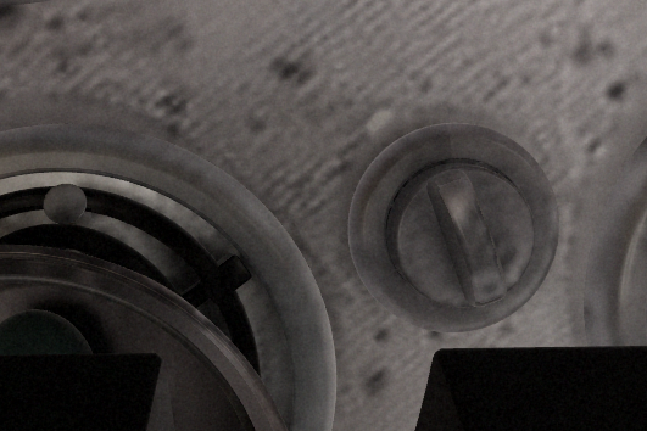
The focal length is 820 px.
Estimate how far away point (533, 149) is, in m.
0.210
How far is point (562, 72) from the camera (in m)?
0.209
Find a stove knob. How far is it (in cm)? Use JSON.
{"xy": [481, 247], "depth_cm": 19.0}
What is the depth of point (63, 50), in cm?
20.4
